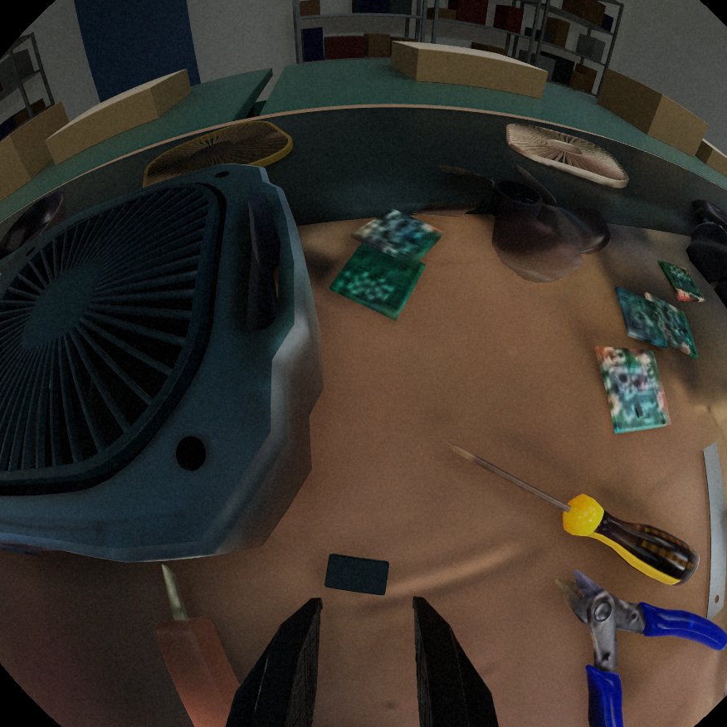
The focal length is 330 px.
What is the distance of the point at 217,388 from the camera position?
0.082 m

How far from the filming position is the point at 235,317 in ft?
0.309

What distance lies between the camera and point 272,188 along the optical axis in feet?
0.441

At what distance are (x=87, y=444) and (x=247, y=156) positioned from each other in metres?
0.264

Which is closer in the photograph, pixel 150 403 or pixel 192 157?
pixel 150 403

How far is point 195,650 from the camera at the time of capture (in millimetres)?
68

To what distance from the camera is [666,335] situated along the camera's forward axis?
14.7 cm

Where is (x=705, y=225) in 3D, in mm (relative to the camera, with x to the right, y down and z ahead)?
(393, -160, 212)

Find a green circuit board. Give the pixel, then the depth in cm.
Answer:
(377, 272), 16.6 cm

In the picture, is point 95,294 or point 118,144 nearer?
point 95,294

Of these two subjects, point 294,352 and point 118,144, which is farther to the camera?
point 118,144

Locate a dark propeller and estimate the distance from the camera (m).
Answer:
[515, 207], 0.185 m

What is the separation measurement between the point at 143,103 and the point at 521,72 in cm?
77.3

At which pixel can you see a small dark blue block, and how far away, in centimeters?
(368,580), 9.2 centimeters

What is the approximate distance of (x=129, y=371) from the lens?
0.107 m

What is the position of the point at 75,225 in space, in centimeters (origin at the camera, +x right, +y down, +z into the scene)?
(-17.6, -8.2, 13.6)

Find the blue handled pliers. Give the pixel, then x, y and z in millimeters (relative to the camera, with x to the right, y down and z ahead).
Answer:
(608, 614), at (89, 93, 73)

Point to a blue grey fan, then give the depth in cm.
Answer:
(109, 334), 9.0 cm

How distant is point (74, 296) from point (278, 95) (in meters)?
0.541

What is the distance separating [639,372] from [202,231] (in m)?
0.221

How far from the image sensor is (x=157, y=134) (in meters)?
0.378

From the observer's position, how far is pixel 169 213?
13.0 cm
